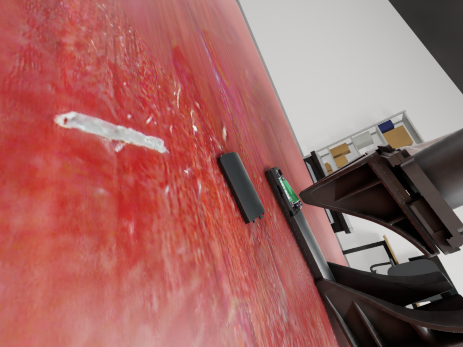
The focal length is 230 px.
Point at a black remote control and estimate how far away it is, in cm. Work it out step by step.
Location: (317, 264)
Endpoints: (271, 168), (324, 278)
Apparent size = √((324 - 271)² + (278 - 168)²) = 122 px
True size ≈ 12.7 cm
Distance = focal length · true size / apparent size = 230 · 12.7 / 122 = 23.9 cm
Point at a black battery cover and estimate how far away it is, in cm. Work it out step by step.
Location: (242, 193)
Endpoints: (226, 153), (255, 218)
Apparent size = √((255 - 226)² + (218 - 153)²) = 71 px
True size ≈ 5.5 cm
Distance = focal length · true size / apparent size = 230 · 5.5 / 71 = 17.8 cm
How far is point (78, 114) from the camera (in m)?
0.10
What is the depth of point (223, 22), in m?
0.41
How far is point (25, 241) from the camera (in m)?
0.07
